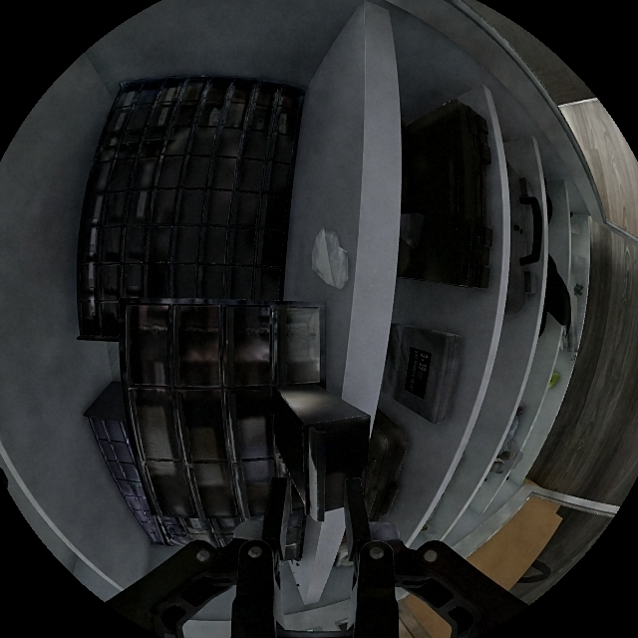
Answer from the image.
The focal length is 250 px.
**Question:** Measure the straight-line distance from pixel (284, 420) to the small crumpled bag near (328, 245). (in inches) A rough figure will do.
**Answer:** 7

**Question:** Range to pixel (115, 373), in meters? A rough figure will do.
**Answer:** 0.47

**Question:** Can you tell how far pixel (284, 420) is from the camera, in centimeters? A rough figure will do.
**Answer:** 24

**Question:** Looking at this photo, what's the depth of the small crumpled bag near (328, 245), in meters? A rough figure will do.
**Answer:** 0.21

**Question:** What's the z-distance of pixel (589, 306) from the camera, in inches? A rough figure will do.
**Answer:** 22

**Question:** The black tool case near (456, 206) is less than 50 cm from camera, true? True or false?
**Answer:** true

